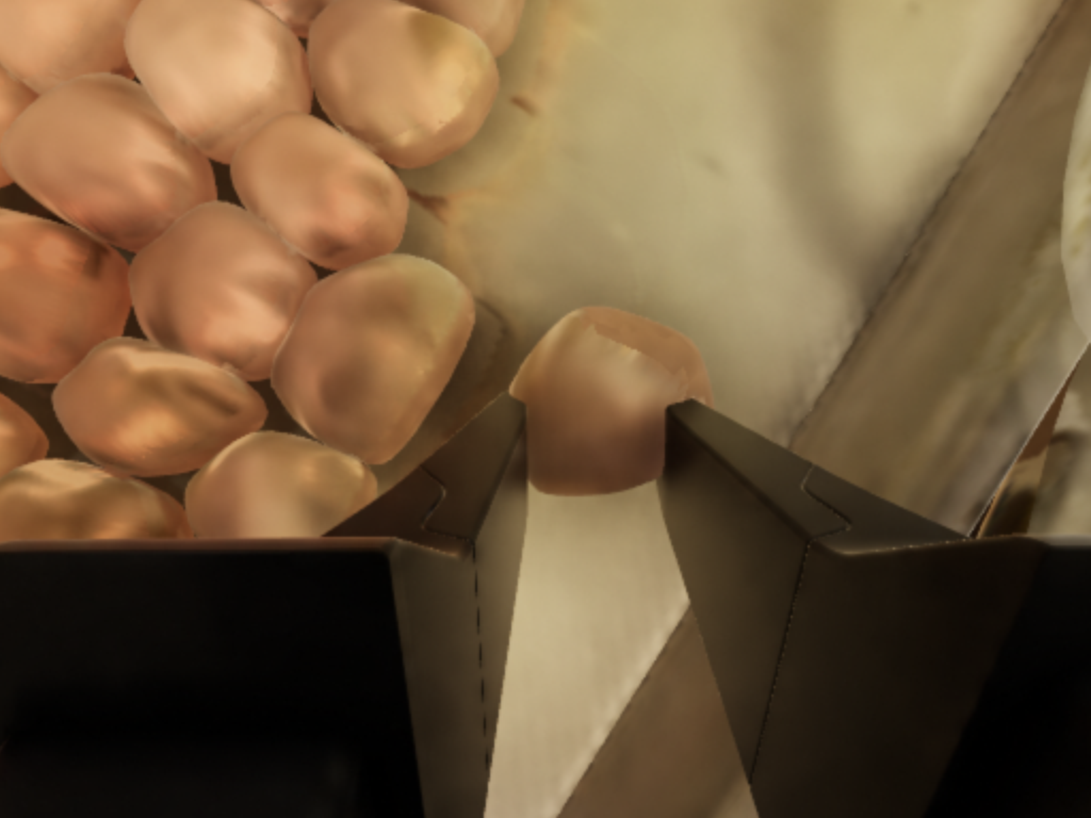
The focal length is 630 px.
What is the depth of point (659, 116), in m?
0.140
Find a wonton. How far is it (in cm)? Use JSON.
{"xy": [572, 401], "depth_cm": 9.6}
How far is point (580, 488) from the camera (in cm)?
10.1
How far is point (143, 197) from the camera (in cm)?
10.4
